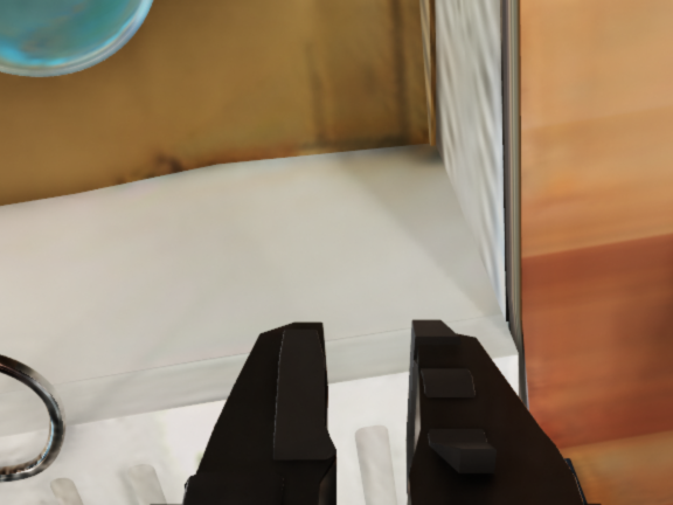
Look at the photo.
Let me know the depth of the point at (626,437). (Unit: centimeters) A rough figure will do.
23 cm

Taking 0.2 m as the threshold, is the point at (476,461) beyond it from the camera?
No

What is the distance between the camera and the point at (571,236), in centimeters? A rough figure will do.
19 cm

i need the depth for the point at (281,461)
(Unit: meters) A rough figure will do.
0.12 m

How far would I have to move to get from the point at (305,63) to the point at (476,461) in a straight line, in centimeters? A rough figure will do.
18 cm

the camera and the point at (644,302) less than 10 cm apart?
No

